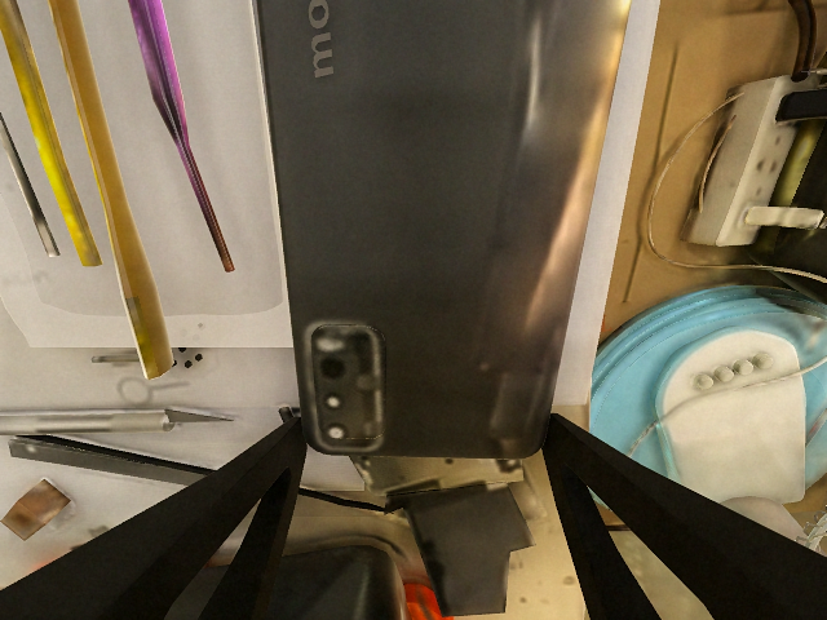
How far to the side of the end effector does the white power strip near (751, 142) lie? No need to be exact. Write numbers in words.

Right by twenty-five centimetres

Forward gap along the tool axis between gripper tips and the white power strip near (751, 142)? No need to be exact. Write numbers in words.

Twenty centimetres

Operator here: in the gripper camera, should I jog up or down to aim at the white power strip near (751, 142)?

Up

